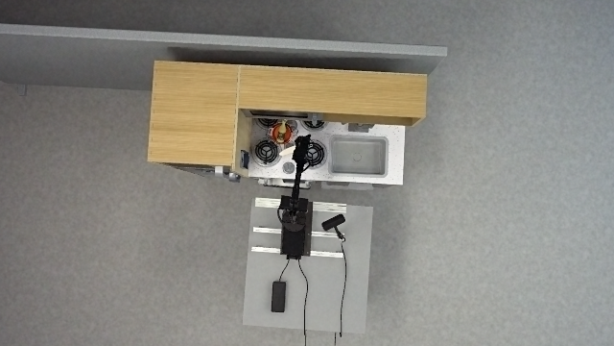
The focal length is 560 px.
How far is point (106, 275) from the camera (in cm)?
306.6
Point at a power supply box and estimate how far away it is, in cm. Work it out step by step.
Pixel: (280, 303)
Edge pixels: (278, 281), (278, 312)
Apparent size = 312 - 281 = 31 px
Physical size ≈ 13.1 cm
Depth = focal length × physical size / apparent size = 560 × 13.1 / 31 = 236.6 cm
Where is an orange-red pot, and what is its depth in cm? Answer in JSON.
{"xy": [290, 135], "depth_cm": 247.8}
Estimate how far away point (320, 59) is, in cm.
222.6
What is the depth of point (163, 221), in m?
3.081
